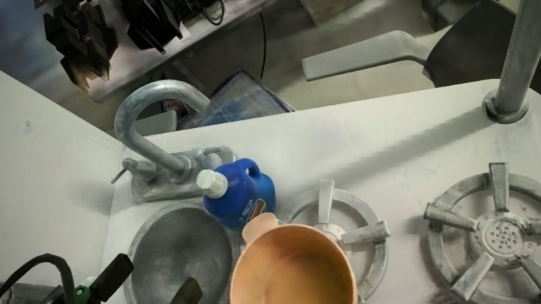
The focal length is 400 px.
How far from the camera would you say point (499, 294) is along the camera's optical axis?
36.9cm

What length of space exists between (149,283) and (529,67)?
490mm

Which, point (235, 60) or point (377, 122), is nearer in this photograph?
point (377, 122)

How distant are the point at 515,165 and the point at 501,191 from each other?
0.149ft

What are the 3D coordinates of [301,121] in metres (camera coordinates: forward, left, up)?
(0.513, -0.039, 0.039)

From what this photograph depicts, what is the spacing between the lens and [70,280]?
20.0 cm

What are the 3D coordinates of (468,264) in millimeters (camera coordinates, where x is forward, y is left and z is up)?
(387, -190, -108)

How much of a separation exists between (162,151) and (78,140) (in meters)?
0.13

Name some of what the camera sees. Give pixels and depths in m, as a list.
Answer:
- tap knob [203, 163]: 0.485 m
- tap spout [168, 162]: 0.491 m

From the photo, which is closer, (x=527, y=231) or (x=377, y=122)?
(x=527, y=231)

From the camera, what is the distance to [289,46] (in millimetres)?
1674

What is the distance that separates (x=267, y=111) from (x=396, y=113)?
976mm

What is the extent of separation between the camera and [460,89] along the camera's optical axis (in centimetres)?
45.5

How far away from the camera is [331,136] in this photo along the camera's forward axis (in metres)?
0.49

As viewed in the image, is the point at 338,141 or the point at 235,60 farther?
the point at 235,60

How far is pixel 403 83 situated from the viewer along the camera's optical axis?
4.729 ft

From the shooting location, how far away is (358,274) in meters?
0.42

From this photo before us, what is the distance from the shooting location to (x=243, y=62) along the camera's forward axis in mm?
1726
